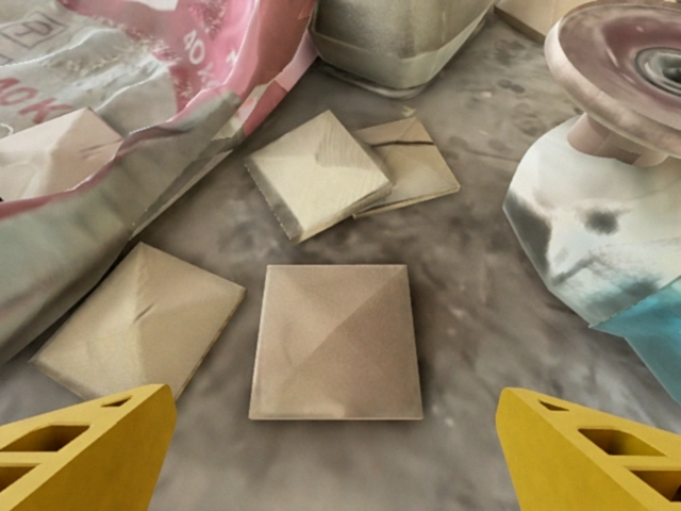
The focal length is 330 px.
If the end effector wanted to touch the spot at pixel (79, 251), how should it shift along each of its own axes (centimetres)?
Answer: Left: 12.3 cm, up: 1.3 cm, forward: 7.5 cm.
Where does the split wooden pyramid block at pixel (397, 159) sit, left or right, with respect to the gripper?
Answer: Right.
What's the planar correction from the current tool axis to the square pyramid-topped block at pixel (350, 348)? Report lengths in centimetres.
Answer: Right: 0.5 cm, down: 2.0 cm.
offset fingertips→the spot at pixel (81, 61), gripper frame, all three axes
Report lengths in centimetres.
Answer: Left: 20.8 cm, up: 11.2 cm, forward: 23.4 cm.
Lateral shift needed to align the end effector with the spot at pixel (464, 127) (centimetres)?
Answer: Right: 8.7 cm.
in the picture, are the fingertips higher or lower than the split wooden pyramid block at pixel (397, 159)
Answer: Lower.
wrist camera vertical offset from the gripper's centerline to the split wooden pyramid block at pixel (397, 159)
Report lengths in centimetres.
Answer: Up: 4.8 cm.
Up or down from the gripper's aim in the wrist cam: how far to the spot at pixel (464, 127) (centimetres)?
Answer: Up: 6.4 cm.
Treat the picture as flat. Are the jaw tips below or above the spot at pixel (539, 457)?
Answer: Above.
